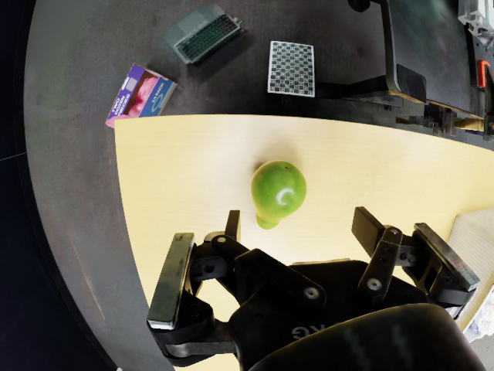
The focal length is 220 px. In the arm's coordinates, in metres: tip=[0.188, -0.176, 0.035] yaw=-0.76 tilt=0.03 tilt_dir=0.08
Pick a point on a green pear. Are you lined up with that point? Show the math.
Green pear: pixel (269, 181)
Where the gripper would land: (285, 188)
Gap right in the image ≈ -0.016 m
Gap up in the image ≈ 0.005 m
Image right, in the arm's axes = (cos(yaw), sin(yaw)) = (cos(-0.76), sin(-0.76)) = (0.725, -0.689)
Image up, in the arm's axes = (-sin(yaw), cos(yaw)) = (0.689, 0.725)
Move = gap right × image right + gap up × image up = -0.016 × (0.725, -0.689) + 0.005 × (0.689, 0.725) = (-0.008, 0.015) m
New position = tip + move = (0.188, -0.176) + (-0.008, 0.015) = (0.180, -0.161) m
Length of the move = √((-0.008)² + 0.015²) = 0.017 m
Lined up (within 0.02 m)? 0.017 < 0.02, so yes
